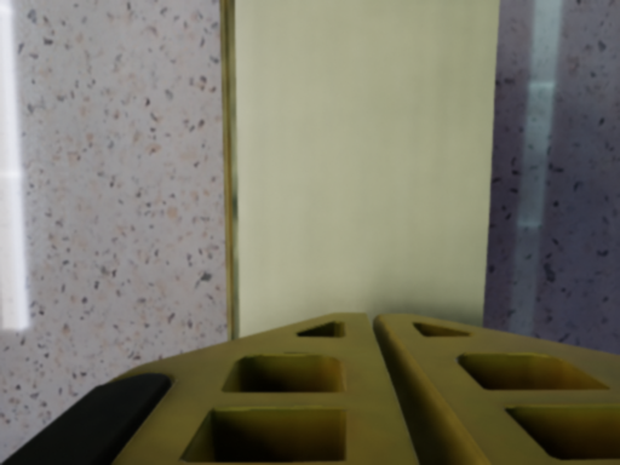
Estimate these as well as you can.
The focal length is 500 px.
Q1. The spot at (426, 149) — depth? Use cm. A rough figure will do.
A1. 8 cm

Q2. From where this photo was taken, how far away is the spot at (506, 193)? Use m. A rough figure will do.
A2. 0.18 m

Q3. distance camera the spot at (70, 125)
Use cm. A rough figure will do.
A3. 18 cm

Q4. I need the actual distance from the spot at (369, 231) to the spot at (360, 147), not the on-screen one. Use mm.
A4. 13 mm

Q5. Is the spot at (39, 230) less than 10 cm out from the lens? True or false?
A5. false

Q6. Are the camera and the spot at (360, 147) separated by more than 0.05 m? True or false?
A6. true

